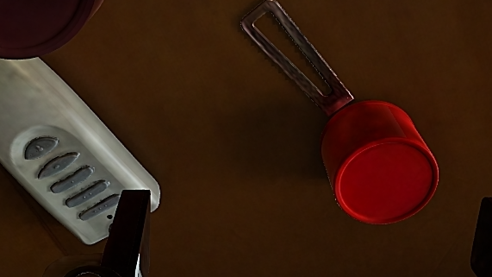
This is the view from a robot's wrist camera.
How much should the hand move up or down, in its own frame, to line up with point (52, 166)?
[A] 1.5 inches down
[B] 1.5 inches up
[A] 1.5 inches down

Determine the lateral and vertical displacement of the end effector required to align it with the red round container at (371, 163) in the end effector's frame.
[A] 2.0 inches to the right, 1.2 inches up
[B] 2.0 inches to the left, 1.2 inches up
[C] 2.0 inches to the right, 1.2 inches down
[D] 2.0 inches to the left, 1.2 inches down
[C] 2.0 inches to the right, 1.2 inches down

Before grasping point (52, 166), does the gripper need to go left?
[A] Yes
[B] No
[A] Yes

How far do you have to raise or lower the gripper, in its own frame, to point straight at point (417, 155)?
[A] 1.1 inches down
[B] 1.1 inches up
[A] 1.1 inches down

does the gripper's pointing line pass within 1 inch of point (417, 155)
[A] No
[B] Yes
[A] No

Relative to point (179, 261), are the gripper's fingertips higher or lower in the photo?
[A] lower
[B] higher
[B] higher

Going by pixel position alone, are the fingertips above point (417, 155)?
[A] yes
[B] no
[B] no

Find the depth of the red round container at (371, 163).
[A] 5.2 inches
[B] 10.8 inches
[B] 10.8 inches

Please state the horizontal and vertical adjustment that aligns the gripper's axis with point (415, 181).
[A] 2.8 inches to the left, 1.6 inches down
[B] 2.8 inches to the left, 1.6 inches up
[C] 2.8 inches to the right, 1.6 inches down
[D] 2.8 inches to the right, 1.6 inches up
[C] 2.8 inches to the right, 1.6 inches down

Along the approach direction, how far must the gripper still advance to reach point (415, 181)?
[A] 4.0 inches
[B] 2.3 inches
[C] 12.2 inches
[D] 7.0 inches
[A] 4.0 inches

